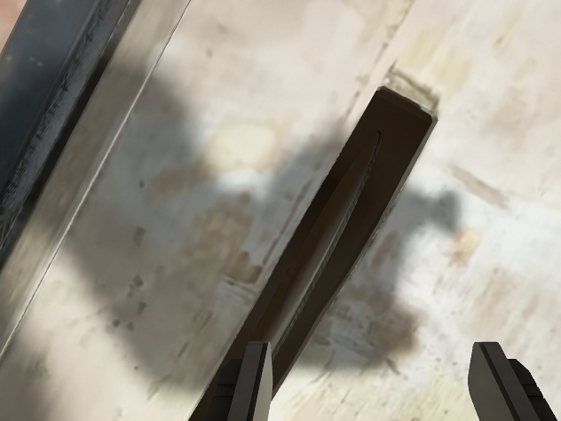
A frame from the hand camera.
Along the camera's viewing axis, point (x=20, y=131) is twenty-six centimetres out.
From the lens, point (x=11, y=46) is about twenty-five centimetres away.
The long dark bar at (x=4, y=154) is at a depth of twenty-six centimetres.
